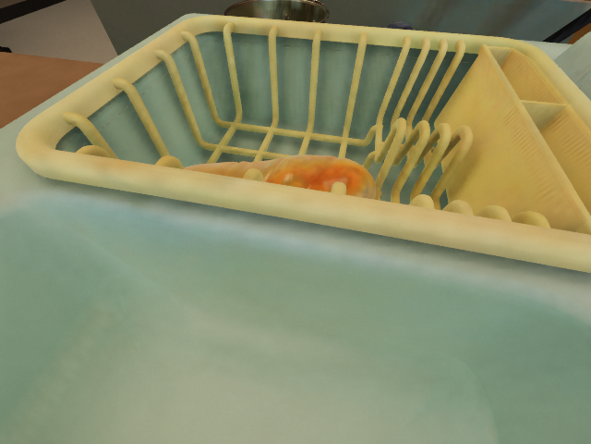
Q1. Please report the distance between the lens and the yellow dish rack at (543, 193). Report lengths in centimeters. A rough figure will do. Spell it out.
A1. Seven centimetres

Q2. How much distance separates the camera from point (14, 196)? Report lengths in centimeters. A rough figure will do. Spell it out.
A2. Seven centimetres

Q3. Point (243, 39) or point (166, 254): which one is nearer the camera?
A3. Point (166, 254)

